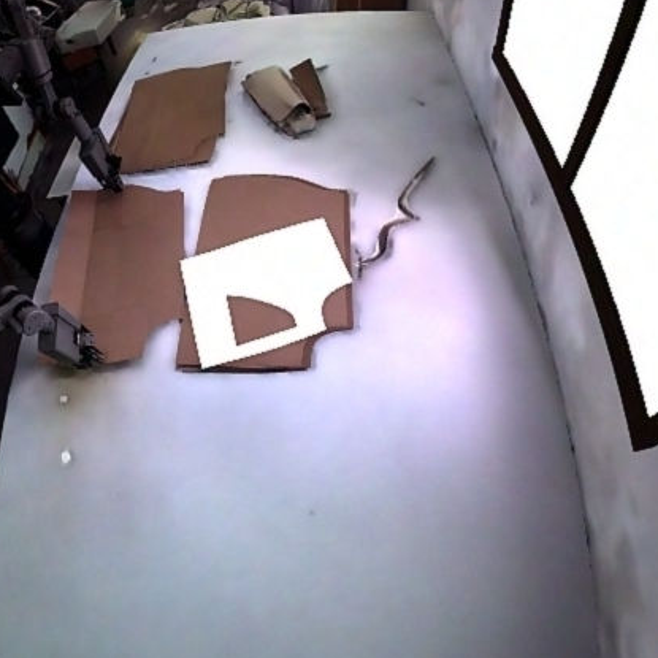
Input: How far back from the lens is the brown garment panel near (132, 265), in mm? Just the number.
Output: 1118
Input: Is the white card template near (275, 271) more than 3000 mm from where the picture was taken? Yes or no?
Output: no
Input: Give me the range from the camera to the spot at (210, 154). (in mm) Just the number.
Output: 1257
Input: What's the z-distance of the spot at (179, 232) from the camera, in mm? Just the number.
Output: 1148
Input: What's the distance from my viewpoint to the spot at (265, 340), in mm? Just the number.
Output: 999
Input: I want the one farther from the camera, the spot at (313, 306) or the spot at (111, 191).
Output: spot at (111, 191)
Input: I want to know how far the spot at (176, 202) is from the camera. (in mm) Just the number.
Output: 1180
